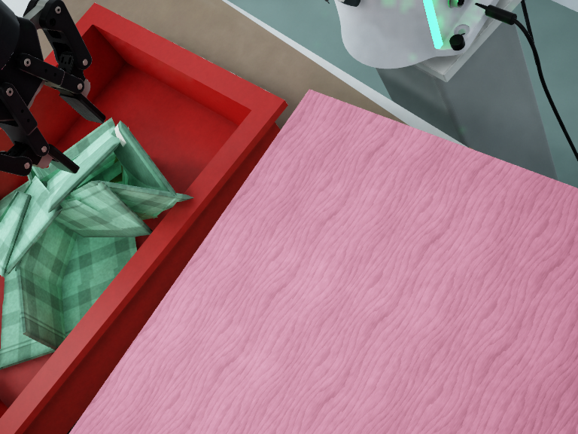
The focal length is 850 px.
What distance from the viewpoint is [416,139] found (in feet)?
2.052

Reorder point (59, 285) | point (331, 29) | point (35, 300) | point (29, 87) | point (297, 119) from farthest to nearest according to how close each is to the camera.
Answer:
point (331, 29) → point (59, 285) → point (35, 300) → point (297, 119) → point (29, 87)

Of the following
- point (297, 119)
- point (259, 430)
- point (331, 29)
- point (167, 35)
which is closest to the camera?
point (259, 430)

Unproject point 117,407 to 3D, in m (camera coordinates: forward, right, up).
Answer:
(0.619, -0.125, -0.138)

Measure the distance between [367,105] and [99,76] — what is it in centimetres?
31.1

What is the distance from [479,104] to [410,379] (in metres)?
0.548

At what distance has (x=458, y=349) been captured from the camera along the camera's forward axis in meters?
0.538

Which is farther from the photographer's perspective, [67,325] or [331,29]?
[331,29]

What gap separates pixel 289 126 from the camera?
67.9 cm

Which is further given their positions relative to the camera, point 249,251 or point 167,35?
point 167,35

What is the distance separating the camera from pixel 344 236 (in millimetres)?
611

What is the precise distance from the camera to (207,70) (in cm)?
78.1

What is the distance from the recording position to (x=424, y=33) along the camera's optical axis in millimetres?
868

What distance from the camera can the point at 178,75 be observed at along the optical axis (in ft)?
2.673

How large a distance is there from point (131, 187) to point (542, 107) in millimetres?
1084

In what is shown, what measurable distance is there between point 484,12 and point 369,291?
42.8cm

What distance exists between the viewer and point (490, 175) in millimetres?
587

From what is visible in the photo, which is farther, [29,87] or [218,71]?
[218,71]

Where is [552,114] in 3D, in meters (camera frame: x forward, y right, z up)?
(1.565, 0.486, 0.189)

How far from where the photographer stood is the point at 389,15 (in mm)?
854

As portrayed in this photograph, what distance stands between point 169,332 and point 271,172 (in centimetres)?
14.5

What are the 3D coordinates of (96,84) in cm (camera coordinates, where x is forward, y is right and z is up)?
(91.7, -20.8, 14.3)

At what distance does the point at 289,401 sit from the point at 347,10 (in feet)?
1.501
